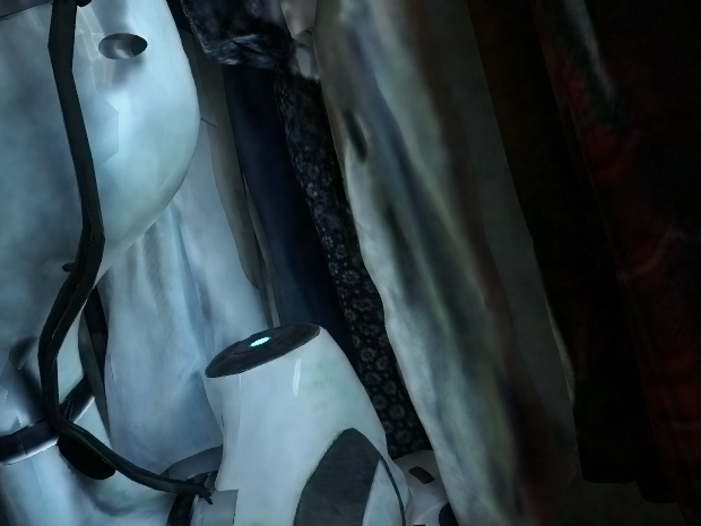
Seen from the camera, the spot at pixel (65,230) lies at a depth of 9.0 inches.
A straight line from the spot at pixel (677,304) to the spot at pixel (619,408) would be 6.5 inches long.
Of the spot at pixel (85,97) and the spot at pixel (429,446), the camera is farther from the spot at pixel (429,446).
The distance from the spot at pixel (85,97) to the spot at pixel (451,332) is 11.0 inches.
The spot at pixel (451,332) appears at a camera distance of 16.6 inches.
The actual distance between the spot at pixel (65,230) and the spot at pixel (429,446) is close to 12.7 inches.
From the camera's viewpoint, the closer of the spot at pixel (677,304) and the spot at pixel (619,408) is the spot at pixel (677,304).
